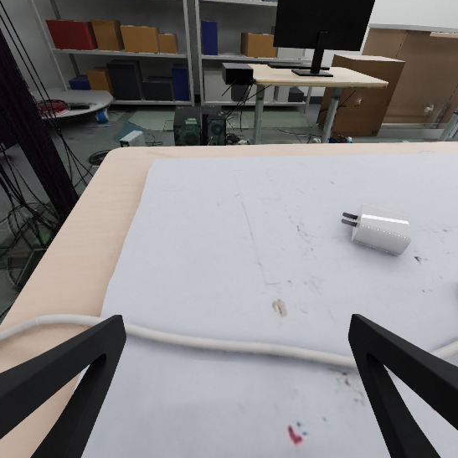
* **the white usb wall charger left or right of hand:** right
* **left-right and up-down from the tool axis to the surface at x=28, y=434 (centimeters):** left 12.8; down 9.3
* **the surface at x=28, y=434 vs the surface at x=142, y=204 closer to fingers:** surface at x=28, y=434
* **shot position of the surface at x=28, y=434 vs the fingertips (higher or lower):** lower
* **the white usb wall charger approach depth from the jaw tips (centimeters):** 14.8
